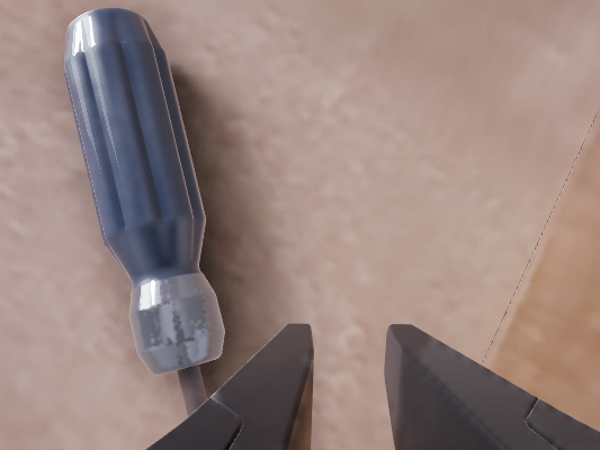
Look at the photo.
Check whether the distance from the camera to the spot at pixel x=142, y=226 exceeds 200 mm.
no
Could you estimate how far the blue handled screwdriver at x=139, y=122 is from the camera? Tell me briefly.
Maybe 159 mm.
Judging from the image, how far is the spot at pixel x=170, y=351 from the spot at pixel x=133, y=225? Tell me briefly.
Estimated: 32 mm.
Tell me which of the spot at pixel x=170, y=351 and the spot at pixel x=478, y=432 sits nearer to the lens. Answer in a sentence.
The spot at pixel x=478, y=432 is in front.
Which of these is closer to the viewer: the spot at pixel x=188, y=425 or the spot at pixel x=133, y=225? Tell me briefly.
The spot at pixel x=188, y=425, by the look of it.
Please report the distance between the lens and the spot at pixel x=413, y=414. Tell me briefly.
89 mm or so.
